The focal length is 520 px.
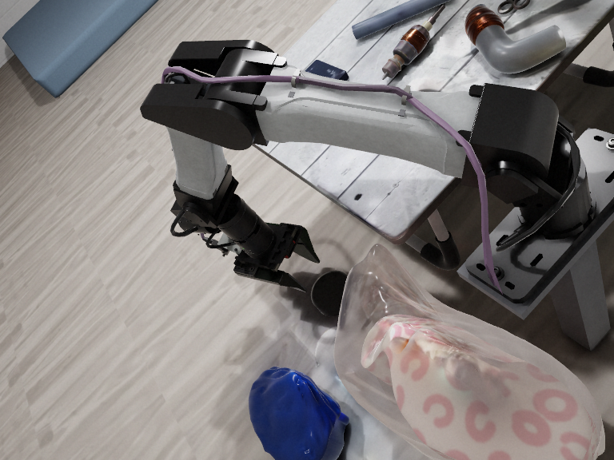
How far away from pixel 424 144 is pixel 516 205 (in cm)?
9.8

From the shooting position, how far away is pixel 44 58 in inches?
88.74

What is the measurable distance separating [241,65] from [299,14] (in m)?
1.229

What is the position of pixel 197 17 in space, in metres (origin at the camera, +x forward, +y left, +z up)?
(2.001, 0.420, 0.814)

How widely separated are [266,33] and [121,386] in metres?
1.131

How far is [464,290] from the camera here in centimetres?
86.0

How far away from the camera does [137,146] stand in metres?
1.677

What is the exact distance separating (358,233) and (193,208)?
40.7cm

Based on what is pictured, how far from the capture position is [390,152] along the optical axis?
1.585 feet

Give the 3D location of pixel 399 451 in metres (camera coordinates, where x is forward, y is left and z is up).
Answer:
(0.773, -0.136, -0.327)

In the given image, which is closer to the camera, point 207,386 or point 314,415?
point 314,415

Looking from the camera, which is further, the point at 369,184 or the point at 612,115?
the point at 612,115

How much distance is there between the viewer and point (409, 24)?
2.700 feet

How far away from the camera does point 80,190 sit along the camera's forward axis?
67.08 inches

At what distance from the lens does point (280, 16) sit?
5.509ft

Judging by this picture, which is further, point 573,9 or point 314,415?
point 314,415

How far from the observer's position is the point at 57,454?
1111 mm

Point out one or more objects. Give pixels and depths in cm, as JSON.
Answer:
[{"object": "copper wound armature", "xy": [406, 55], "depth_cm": 74.9}, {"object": "clear plastic bag", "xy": [530, 408], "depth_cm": 50.7}, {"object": "blue plastic bag", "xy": [297, 402], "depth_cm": 76.8}, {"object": "grey elbow pipe", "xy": [481, 21], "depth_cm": 67.8}]
